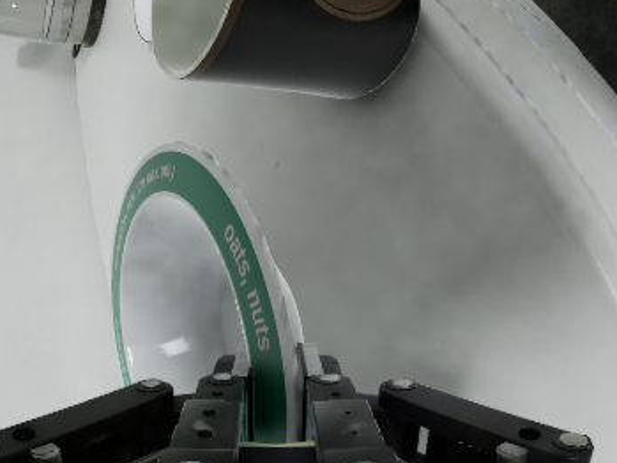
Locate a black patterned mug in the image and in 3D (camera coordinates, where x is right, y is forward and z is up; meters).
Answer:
[269, 11], at (-0.012, 0.140, 0.074)

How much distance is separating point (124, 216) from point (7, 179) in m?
0.580

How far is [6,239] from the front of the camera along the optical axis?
1.894 ft

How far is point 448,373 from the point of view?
7.20 inches

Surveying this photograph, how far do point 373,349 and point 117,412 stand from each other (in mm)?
149

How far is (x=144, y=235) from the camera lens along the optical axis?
0.688 ft

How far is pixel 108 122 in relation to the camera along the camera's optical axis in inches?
23.50

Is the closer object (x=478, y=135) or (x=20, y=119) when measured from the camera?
(x=478, y=135)

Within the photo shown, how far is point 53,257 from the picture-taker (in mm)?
608

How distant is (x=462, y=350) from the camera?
17.7 cm

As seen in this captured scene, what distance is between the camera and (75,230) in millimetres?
651

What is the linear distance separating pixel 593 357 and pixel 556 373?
0.053 feet

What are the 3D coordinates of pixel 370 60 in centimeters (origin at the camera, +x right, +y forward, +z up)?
(2.7, 18.1, 7.1)

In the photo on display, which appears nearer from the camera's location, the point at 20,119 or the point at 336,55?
the point at 336,55

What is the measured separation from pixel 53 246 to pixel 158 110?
0.333 metres

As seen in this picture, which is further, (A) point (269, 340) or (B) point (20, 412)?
(B) point (20, 412)

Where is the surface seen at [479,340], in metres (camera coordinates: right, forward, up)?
(0.069, 0.171, -0.043)

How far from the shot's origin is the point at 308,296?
256 mm
